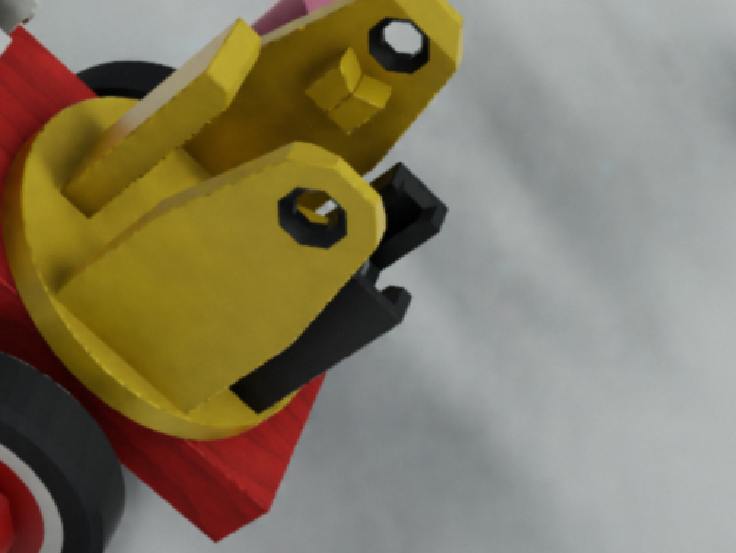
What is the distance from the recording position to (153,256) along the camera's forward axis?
281mm

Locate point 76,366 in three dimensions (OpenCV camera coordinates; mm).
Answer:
(-44, 14, 294)

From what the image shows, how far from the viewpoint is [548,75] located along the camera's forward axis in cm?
52.7

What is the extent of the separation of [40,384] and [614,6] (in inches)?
12.83

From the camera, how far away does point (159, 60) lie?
41.6 centimetres

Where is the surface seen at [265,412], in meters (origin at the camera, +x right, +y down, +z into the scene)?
(-0.016, 0.022, 0.312)

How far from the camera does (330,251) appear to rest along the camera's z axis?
0.27m

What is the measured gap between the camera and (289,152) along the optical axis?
0.870 ft

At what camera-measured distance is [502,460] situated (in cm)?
43.3

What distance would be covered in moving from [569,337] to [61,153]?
0.20 meters

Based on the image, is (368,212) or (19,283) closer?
(368,212)

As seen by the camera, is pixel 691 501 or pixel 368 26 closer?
pixel 368 26

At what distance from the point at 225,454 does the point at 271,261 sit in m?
0.05

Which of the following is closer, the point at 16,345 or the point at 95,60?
the point at 16,345

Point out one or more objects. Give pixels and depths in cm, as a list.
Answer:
- turntable [236,266]: 27.8 cm

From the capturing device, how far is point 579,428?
1.509 feet

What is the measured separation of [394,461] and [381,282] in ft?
0.15

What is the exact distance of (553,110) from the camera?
0.52 m
